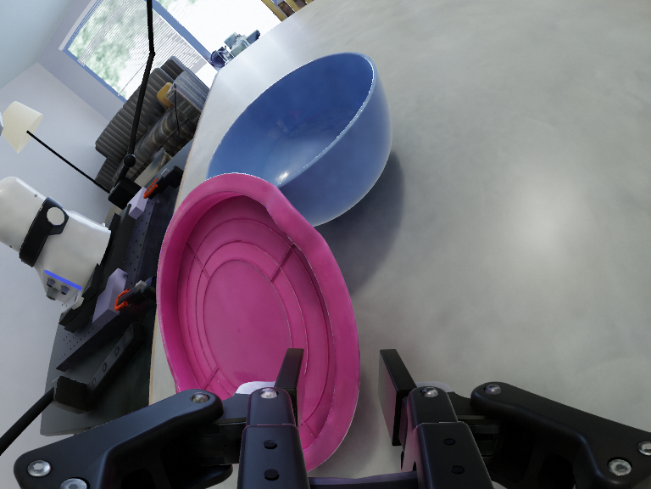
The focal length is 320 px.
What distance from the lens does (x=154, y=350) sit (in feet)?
0.963

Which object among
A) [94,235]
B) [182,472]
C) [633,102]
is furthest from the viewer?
[94,235]

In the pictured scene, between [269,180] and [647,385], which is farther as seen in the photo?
[269,180]

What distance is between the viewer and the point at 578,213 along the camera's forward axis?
13.4 cm

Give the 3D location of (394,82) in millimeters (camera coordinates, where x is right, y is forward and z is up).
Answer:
(69, 284, 161)

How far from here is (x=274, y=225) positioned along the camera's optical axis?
6.27 inches

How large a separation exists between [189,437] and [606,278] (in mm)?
182

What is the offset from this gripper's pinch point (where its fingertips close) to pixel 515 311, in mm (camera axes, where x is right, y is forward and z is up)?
(87, 10, 22)

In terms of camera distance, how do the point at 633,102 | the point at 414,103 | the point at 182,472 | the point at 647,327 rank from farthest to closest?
the point at 414,103, the point at 633,102, the point at 647,327, the point at 182,472

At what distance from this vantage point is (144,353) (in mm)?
348

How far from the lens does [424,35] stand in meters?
0.304

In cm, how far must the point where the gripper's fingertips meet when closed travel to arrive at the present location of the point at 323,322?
2.7

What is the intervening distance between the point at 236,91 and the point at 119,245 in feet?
1.230

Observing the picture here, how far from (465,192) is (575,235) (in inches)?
2.90

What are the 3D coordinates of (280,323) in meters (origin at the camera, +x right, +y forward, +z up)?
(-0.023, 0.159, -0.041)

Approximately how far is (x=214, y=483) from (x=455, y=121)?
0.828 feet

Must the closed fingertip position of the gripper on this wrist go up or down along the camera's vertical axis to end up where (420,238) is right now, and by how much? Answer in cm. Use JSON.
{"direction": "up", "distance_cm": 5.8}

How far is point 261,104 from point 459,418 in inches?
10.82

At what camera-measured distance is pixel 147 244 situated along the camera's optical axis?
0.456 meters

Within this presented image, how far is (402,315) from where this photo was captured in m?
0.169

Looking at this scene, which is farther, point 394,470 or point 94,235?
point 94,235

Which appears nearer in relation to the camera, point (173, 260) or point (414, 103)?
point (173, 260)

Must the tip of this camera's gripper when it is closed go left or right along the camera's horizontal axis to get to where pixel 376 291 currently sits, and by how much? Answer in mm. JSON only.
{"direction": "right", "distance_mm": 24}

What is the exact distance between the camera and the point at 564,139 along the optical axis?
15.6cm

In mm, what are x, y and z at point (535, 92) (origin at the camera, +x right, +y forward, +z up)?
(157, 184, 113)

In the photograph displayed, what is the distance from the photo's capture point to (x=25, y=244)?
13.63 inches

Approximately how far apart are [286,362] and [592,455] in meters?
0.099
